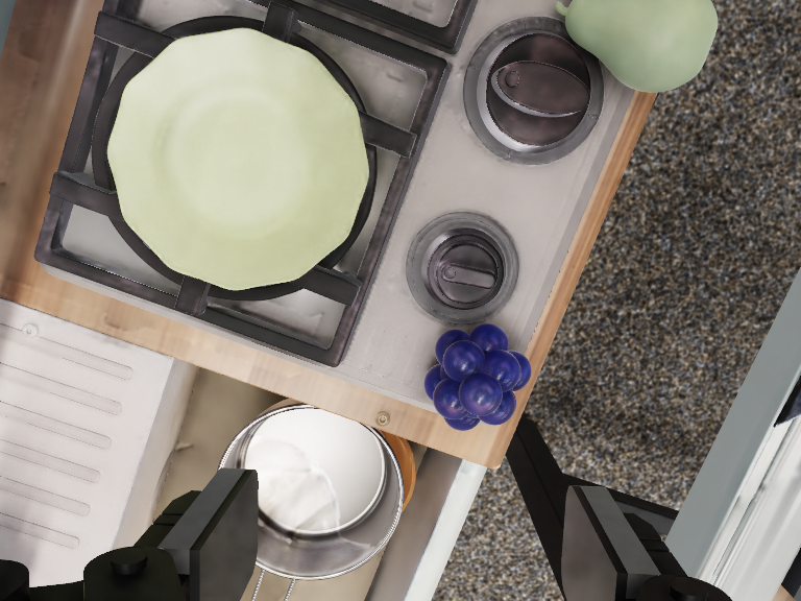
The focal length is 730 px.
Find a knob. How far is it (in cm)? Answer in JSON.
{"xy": [529, 69], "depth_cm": 28.4}
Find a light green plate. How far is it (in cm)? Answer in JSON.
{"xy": [210, 189], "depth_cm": 28.9}
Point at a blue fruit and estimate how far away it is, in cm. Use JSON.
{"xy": [493, 375], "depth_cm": 30.0}
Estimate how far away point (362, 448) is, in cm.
40.0
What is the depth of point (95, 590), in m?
0.097
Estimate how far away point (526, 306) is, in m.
0.324
